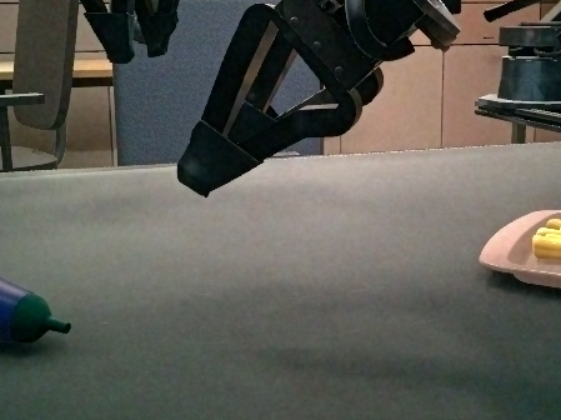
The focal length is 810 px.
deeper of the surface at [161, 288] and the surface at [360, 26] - The surface at [161, 288]
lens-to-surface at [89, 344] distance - 0.365 m
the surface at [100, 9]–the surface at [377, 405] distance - 0.301 m
